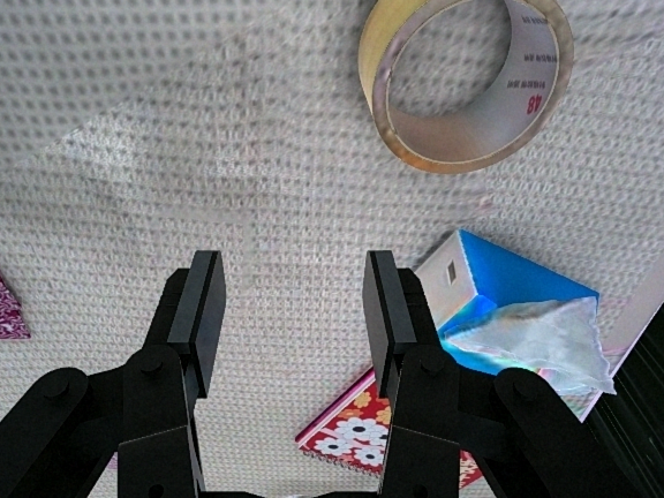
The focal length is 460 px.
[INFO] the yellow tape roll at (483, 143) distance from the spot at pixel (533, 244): 12.6 cm
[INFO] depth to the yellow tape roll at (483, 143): 23.8 cm
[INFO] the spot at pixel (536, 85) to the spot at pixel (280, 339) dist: 25.9 cm
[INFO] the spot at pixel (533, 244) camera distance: 33.4 cm
